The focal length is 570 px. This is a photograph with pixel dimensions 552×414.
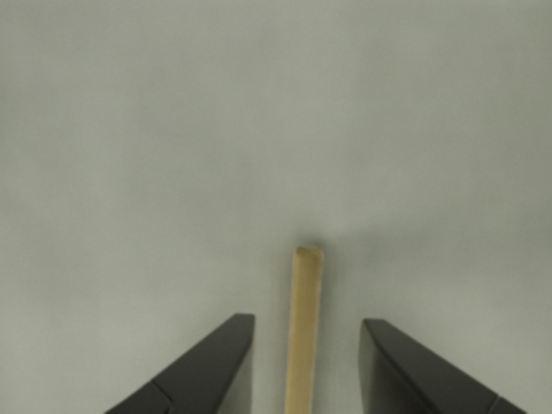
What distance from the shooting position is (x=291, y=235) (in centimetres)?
12.1

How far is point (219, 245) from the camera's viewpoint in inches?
4.78

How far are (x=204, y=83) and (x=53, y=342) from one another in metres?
0.07

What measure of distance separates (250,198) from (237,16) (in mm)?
36

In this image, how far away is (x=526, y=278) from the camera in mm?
123

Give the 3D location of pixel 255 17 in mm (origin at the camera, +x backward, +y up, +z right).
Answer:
(-107, 35, -4)

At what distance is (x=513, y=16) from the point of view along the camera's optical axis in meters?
0.11

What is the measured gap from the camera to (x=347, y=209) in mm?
119

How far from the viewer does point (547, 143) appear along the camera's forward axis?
11.4 cm

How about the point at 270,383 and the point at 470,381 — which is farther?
the point at 270,383

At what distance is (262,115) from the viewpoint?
0.11m

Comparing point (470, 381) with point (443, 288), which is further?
point (443, 288)

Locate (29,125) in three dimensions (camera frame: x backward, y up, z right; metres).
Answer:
(-0.114, 0.016, -0.050)

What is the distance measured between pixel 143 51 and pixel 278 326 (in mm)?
64

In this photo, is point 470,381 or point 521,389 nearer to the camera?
point 470,381

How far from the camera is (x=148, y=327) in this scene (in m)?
0.13

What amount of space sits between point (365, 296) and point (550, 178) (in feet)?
0.14
